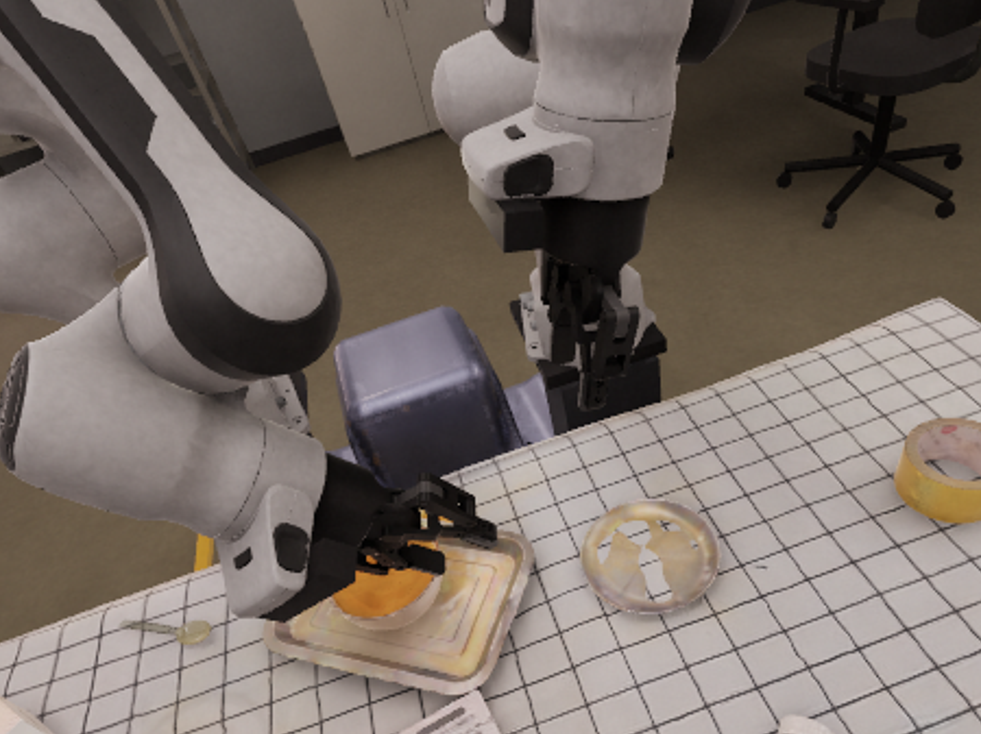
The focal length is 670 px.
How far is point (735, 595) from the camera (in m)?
0.634
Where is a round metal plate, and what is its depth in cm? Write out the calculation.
Position in the image: (679, 569)
Endpoints: (580, 556), (721, 556)
Span in the image = 721 - 580 = 141 px
Actual span ~ 14.0 cm
Depth = focal length * actual span / span in the image = 670 * 14.0 / 141 = 66.5 cm
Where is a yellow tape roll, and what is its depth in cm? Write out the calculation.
Position in the image: (936, 438)
Endpoints: (940, 520), (973, 420)
Span in the image = sqrt((973 - 940)**2 + (520 - 420)**2) = 105 px
Actual span ~ 10.7 cm
Depth = focal length * actual span / span in the image = 670 * 10.7 / 105 = 68.3 cm
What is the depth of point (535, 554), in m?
0.710
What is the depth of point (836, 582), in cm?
62.5
